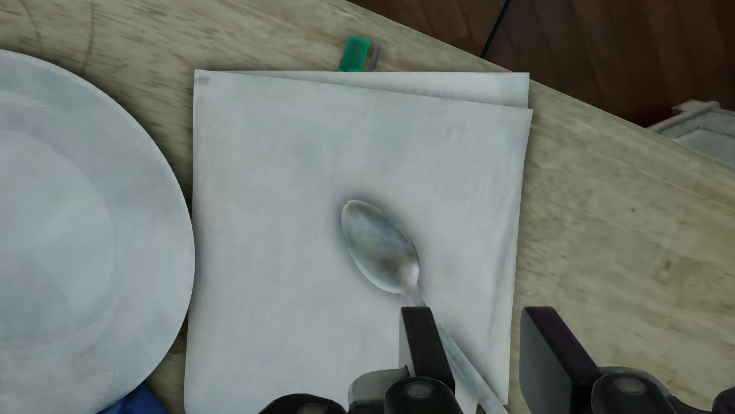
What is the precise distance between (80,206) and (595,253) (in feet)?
0.79

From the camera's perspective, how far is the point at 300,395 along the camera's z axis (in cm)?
12.1

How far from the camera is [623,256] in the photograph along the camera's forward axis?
1.173ft

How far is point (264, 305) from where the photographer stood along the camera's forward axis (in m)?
0.35

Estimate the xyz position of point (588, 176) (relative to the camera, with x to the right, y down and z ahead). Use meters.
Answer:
(0.104, -0.014, 0.346)

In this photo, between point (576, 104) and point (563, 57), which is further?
point (563, 57)

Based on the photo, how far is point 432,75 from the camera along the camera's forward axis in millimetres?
326

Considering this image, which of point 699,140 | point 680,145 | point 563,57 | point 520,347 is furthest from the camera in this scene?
point 563,57

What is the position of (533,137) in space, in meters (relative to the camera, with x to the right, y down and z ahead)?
(0.076, -0.032, 0.339)

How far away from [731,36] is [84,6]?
1236mm

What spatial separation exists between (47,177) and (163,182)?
0.05 m

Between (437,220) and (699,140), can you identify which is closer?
(437,220)

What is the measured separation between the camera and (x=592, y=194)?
1.142 feet

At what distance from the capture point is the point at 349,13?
12.70 inches

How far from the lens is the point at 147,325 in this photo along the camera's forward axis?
1.093 feet

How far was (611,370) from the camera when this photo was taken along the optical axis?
14.3 cm

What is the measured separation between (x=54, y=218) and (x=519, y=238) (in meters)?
0.21
